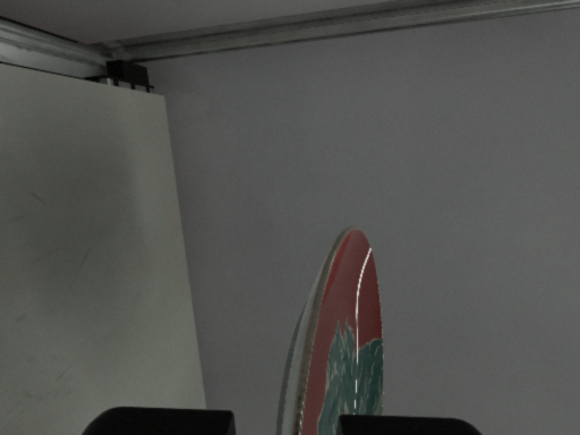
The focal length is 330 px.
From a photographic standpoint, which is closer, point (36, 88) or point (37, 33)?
point (36, 88)

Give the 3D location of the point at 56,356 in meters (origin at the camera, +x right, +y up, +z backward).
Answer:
(-0.207, -0.123, -0.294)

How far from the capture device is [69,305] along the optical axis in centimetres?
30.8

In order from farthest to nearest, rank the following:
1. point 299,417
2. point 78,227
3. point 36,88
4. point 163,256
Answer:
1. point 163,256
2. point 78,227
3. point 36,88
4. point 299,417

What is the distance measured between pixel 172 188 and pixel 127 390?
0.847 feet

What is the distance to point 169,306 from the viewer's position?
465 millimetres

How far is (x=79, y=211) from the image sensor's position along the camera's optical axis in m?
0.319

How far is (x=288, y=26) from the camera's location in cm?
38.6

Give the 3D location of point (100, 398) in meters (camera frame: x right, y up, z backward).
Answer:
(-0.196, -0.187, -0.343)

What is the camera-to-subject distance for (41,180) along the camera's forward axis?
281 millimetres

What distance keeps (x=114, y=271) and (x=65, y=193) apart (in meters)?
0.102

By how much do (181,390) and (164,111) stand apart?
40.6cm

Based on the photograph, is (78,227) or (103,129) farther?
(103,129)

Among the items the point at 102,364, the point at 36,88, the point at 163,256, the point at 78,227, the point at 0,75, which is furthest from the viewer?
the point at 163,256

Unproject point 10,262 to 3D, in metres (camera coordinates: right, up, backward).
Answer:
(-0.216, -0.035, -0.257)

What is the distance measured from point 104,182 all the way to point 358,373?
0.310 meters

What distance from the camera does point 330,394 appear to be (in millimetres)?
203

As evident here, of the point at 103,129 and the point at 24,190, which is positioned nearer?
the point at 24,190

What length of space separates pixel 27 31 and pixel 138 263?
10.10 inches

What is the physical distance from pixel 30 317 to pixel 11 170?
11.9 centimetres

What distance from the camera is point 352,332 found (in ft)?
0.861

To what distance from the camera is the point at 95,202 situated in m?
0.338

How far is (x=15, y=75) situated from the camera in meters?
0.261
